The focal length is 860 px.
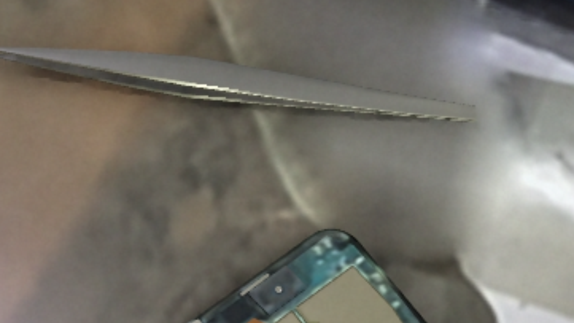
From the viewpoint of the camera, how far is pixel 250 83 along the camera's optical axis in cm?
23.1

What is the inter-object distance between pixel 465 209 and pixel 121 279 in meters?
0.092

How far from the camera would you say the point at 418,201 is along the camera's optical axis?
0.228 metres

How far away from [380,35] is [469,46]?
1.05 inches

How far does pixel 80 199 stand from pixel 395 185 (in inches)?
3.26

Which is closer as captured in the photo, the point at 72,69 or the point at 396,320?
the point at 396,320

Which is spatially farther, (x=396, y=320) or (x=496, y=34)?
(x=496, y=34)

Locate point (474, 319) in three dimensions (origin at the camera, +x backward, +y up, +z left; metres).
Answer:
(-0.216, -0.040, -0.047)

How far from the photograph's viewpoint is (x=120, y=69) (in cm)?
22.7

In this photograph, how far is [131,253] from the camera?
0.214 m

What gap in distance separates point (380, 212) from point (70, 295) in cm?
8.2

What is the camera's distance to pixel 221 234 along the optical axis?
218 millimetres

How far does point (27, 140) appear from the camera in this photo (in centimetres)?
22.4

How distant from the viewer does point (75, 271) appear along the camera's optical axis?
21.0 cm

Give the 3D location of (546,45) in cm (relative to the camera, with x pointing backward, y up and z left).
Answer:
(-25.5, 3.5, -7.7)

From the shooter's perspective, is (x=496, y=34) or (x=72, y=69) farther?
(x=496, y=34)

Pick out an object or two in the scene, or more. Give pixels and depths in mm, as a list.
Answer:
- silver tweezers (118, 67): 227 mm

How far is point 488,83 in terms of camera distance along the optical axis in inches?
9.74
